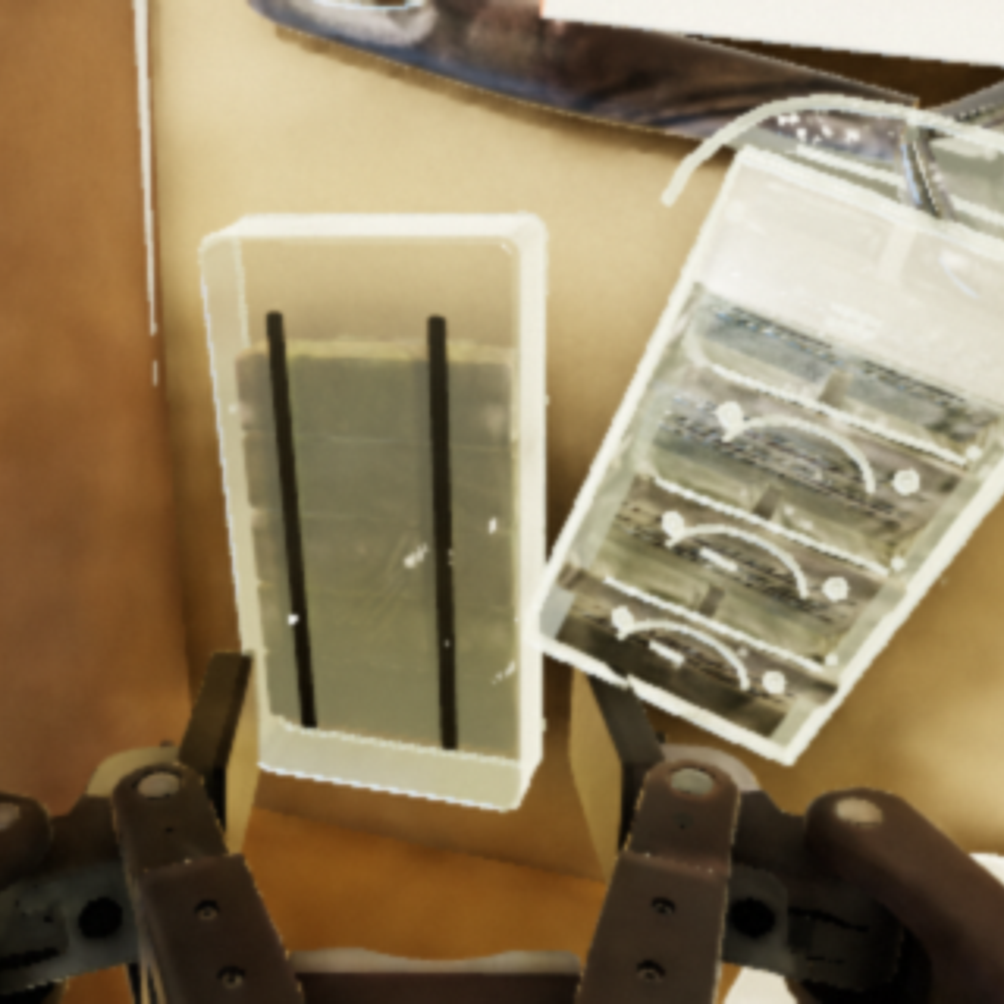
Input: Hey, how wide's the clear razor cartridge pack at (920, 374), in mm? Answer in a sentence.
Output: A grasp on the clear razor cartridge pack at (920, 374) requires a jaw opening of about 45 mm.
Input: Longest visible extent of the clear razor cartridge pack at (920, 374), in mm? Answer in a sentence.
Output: Taking its longest dimension, the clear razor cartridge pack at (920, 374) measures about 90 mm.
Input: Tell me the distance between the camera and the clear razor cartridge pack at (920, 374). Report lengths in mm. Answer in a sentence.
Output: From the lens, the clear razor cartridge pack at (920, 374) is about 124 mm away.
